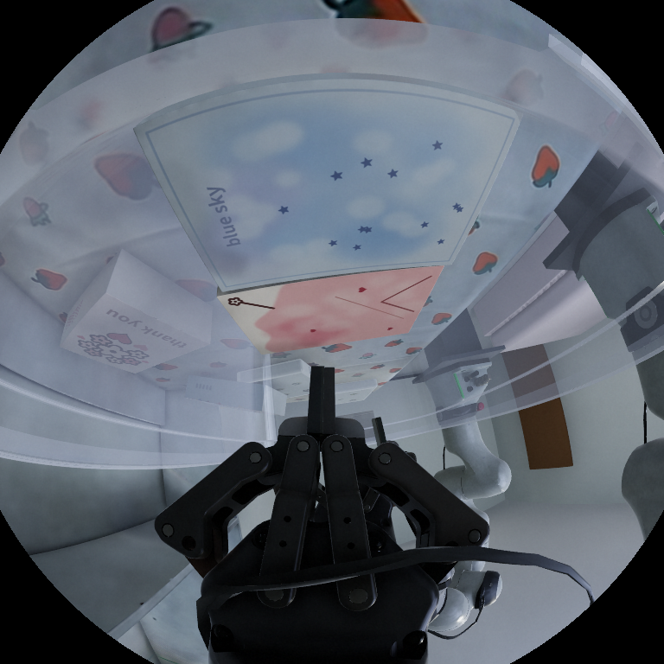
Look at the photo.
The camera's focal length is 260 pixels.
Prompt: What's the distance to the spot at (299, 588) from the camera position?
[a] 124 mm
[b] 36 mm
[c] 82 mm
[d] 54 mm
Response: d

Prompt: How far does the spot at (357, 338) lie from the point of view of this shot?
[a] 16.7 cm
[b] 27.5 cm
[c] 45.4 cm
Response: b

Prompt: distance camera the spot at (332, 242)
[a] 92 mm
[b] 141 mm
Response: b

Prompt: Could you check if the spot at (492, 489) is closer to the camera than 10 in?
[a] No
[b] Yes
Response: a

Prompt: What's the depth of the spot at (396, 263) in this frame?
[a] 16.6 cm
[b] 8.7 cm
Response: a

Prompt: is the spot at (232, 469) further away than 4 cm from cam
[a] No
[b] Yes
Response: b

